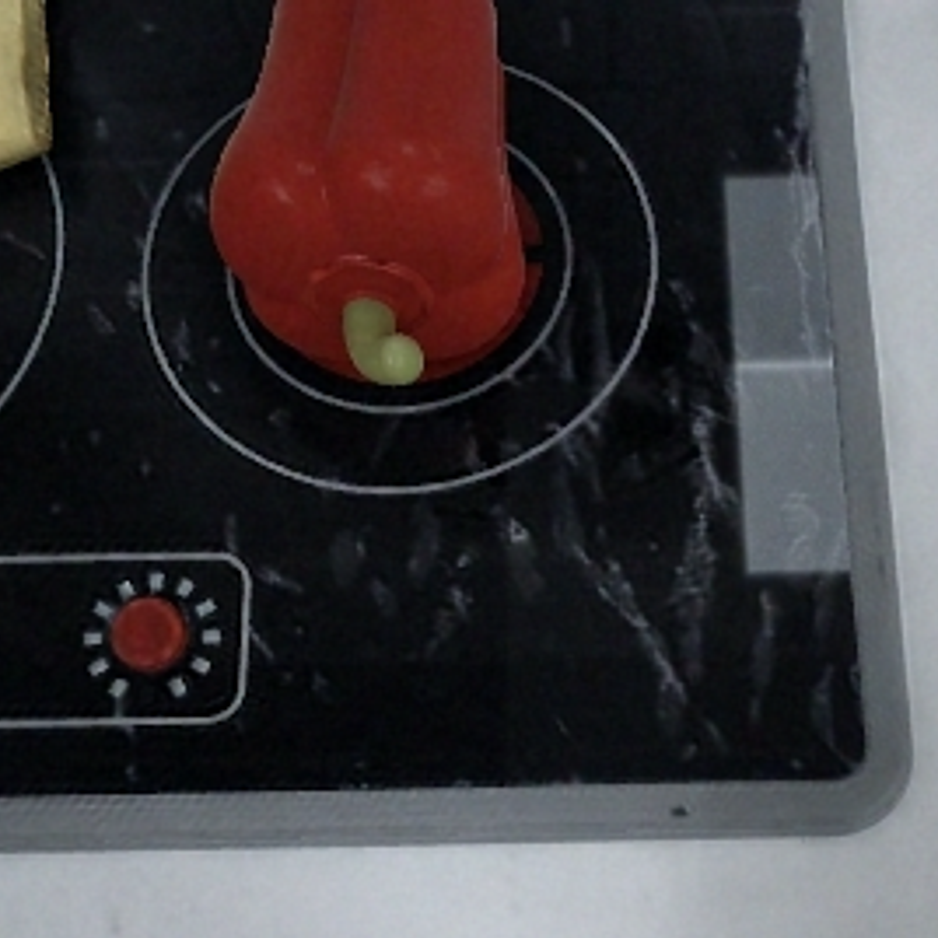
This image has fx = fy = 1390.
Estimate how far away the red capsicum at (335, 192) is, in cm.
20.4
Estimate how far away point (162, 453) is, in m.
0.234
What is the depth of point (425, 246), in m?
0.205
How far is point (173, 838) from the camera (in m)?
0.214
